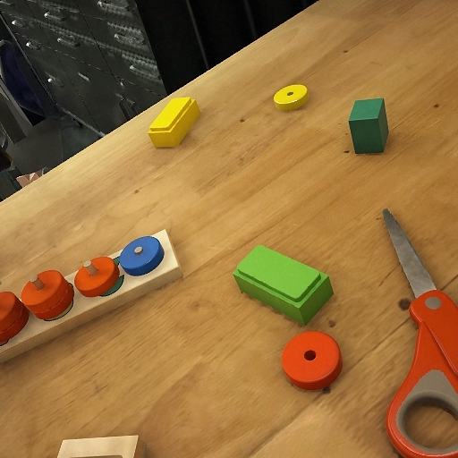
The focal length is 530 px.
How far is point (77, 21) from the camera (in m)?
1.60
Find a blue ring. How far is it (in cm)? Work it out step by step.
Position in the image: (135, 265)
Opposite edges: (123, 268), (160, 243)
Size in pixels = √((160 − 123)² + (268 − 243)²) = 45 px
Real size ≈ 3.6 cm
Depth = focal length × real size ÷ size in pixels = 530 × 3.6 ÷ 45 = 42.4 cm
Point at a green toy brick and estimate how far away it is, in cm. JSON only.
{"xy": [301, 294], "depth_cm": 34.0}
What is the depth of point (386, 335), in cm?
32.7
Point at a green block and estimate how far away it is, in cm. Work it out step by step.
Position in the image: (374, 139)
Opposite edges: (365, 99), (371, 152)
Size in pixels = √((371 − 365)² + (152 − 99)²) = 53 px
Real size ≈ 4.6 cm
Depth = focal length × real size ÷ size in pixels = 530 × 4.6 ÷ 53 = 46.0 cm
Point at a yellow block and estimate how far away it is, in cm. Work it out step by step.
Position in the image: (174, 116)
Opposite edges: (155, 146), (191, 99)
Size in pixels = √((191 − 155)² + (146 − 99)²) = 59 px
Real size ≈ 6.8 cm
Depth = focal length × real size ÷ size in pixels = 530 × 6.8 ÷ 59 = 61.1 cm
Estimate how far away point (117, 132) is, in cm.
65.2
